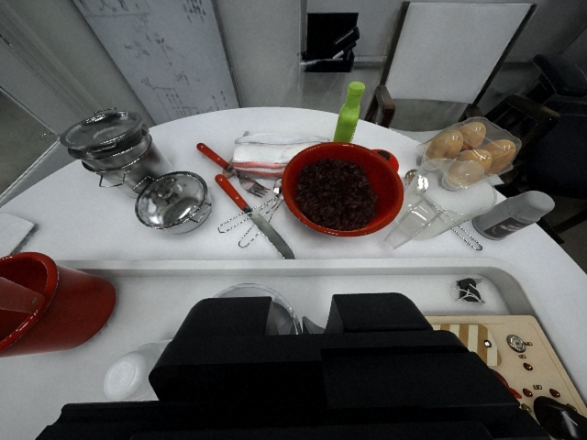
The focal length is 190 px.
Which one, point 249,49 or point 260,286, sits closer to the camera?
point 260,286

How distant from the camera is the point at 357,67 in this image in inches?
35.92

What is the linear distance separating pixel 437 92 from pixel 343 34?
500mm

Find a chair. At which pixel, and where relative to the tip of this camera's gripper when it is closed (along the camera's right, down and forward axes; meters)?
(462, 71), offset (0.721, -0.717, 0.655)

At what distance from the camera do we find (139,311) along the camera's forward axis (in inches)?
8.88

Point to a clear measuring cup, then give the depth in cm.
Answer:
(435, 208), 20.3 cm

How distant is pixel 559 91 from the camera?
0.57 meters

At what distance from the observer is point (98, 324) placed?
0.21 meters

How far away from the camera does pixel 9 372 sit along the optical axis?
0.20 meters

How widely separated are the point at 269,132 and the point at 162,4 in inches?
35.61

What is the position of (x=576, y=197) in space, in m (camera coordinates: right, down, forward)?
(1.032, -0.082, 0.684)

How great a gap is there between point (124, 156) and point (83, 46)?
4.108 ft

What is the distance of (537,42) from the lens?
794mm

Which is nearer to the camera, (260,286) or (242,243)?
(260,286)

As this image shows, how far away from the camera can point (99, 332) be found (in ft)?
0.70

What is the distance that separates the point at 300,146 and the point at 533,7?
3.516 feet

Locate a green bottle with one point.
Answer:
[357,90]

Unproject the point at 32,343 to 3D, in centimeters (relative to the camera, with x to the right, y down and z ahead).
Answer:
(-22.6, 10.7, 16.2)

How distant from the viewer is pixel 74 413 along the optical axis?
3.3cm

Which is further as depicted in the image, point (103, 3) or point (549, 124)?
point (103, 3)
